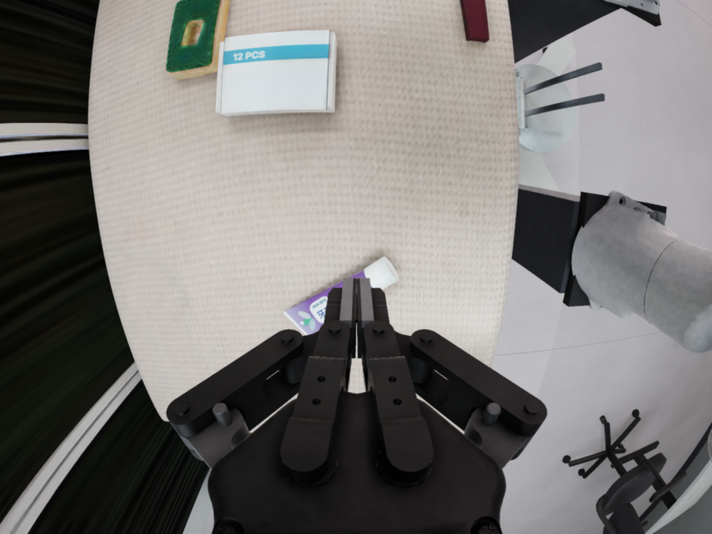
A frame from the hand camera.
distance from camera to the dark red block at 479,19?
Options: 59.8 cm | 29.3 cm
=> 29.3 cm
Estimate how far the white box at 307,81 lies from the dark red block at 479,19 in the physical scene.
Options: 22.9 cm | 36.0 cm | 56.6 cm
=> 22.9 cm
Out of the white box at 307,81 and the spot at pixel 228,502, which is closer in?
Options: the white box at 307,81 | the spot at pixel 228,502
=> the spot at pixel 228,502
